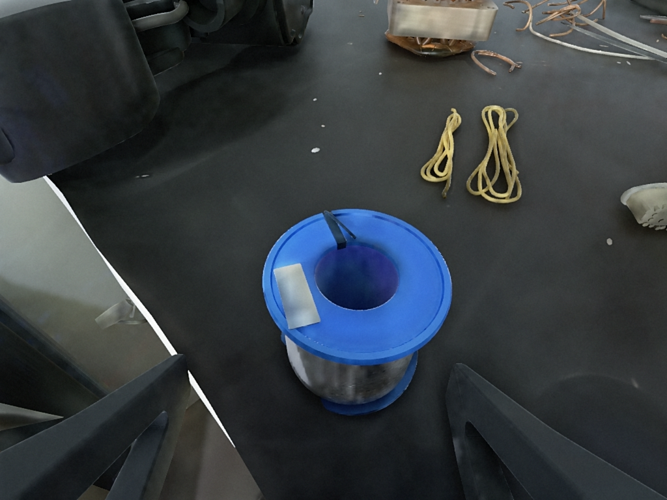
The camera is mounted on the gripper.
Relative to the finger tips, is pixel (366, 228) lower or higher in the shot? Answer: higher
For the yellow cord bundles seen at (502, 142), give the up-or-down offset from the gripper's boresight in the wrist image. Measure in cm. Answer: up by 4.2 centimeters
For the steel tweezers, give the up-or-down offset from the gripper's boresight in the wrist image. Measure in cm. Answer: up by 9.3 centimeters
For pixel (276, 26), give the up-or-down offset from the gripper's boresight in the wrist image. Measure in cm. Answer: up by 10.5 centimeters
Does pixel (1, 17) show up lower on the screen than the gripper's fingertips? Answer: no
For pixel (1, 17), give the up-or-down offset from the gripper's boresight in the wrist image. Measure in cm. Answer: up by 9.5 centimeters
